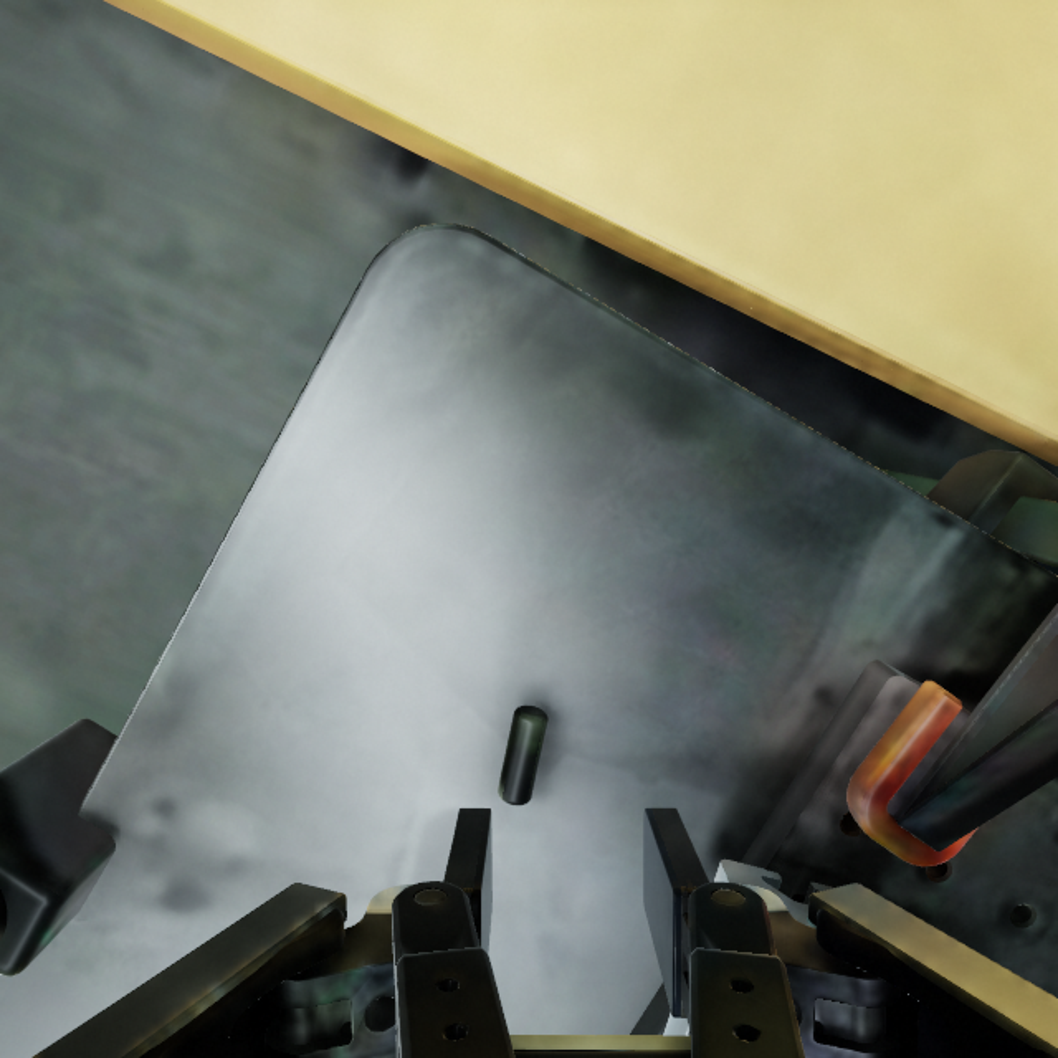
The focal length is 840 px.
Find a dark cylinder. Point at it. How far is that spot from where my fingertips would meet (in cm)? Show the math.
Where the fingertips would meet: pixel (566, 855), depth ≈ 17.6 cm
Dark cylinder: pixel (516, 748), depth ≈ 20.9 cm
Ahead = object depth − fingertip depth = 20.9 − 17.6 = 3.3 cm
Right of the fingertips ≈ -1.1 cm
Down from the fingertips ≈ -1.4 cm
Distance = √(ahead² + right² + down²) = √(3.3² + (-1.1)² + (-1.4)²) = 3.7 cm
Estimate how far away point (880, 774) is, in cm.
19.6
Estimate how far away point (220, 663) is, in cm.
21.5
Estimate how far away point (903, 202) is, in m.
0.21
